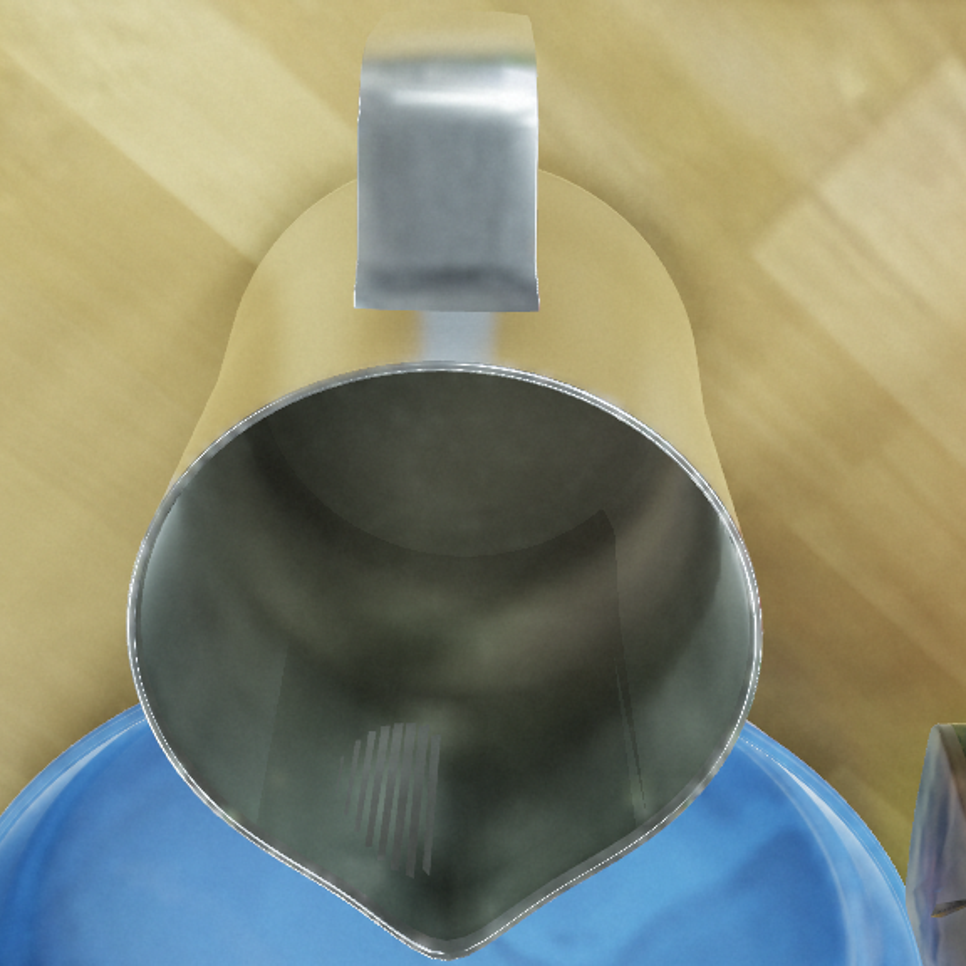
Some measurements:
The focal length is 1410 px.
How wide do my fingers need to spread to hold the silver metal pitcher at pixel (x=436, y=473)?
A) 4 cm
B) 7 cm
B
What's your best estimate of how long the silver metal pitcher at pixel (x=436, y=473) is?
A) 16 cm
B) 9 cm
C) 28 cm
B
Estimate depth: the silver metal pitcher at pixel (x=436, y=473).
A) 51 cm
B) 23 cm
C) 11 cm
B
